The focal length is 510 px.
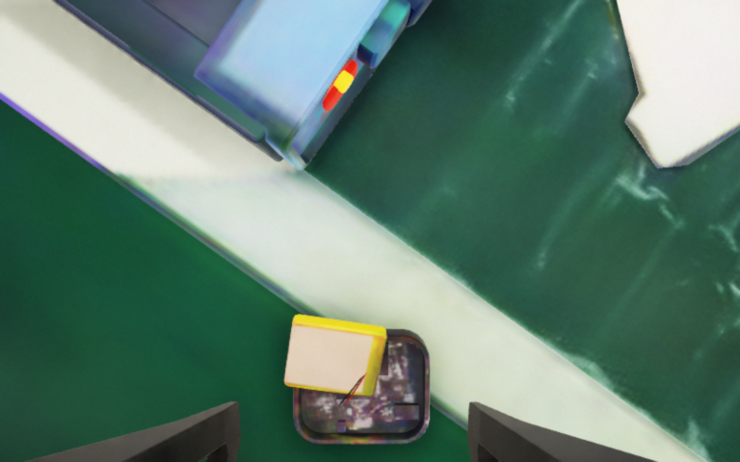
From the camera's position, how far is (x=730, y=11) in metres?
0.204

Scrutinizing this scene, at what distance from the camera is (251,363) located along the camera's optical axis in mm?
202

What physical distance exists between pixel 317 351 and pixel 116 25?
4.62 inches

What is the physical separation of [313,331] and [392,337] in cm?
2.9

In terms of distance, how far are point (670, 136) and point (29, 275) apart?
0.258 m

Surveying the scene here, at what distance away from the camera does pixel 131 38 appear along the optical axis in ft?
0.443

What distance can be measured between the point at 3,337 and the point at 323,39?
6.75 inches

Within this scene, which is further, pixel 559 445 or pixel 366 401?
pixel 366 401

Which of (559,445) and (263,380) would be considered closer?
(559,445)

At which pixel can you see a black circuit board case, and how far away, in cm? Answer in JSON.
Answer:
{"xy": [343, 385], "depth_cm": 18.4}

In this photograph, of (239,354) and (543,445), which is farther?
(239,354)

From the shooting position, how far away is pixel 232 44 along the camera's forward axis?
0.135 m

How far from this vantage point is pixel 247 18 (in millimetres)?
135

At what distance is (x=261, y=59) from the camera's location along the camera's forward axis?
0.445 ft

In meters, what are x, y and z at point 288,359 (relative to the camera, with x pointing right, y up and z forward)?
(-0.029, -0.045, 0.181)

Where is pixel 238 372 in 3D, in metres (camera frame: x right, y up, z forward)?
(-0.052, -0.056, 0.202)

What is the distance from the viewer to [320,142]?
0.196 m

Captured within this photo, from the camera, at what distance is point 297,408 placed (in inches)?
7.42
